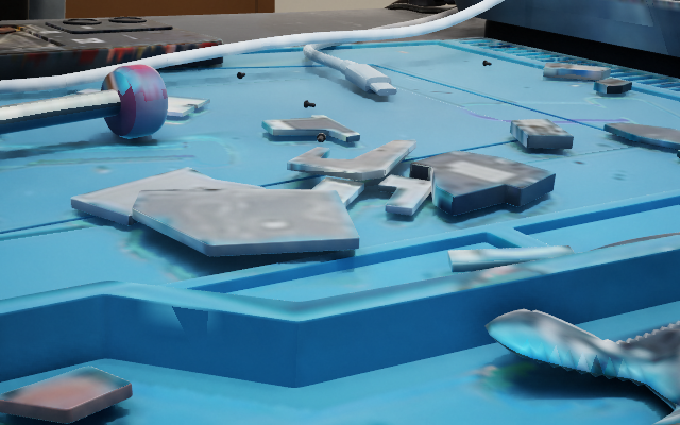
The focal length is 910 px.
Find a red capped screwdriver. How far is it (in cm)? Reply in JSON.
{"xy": [134, 88], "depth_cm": 21.8}
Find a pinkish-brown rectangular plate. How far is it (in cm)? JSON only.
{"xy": [44, 396], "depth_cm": 10.5}
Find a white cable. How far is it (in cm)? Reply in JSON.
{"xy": [44, 83], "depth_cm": 27.8}
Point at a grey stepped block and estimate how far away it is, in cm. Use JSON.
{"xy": [473, 176], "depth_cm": 19.1}
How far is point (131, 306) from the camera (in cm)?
11.8
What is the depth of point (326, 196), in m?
0.17
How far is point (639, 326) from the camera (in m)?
0.14
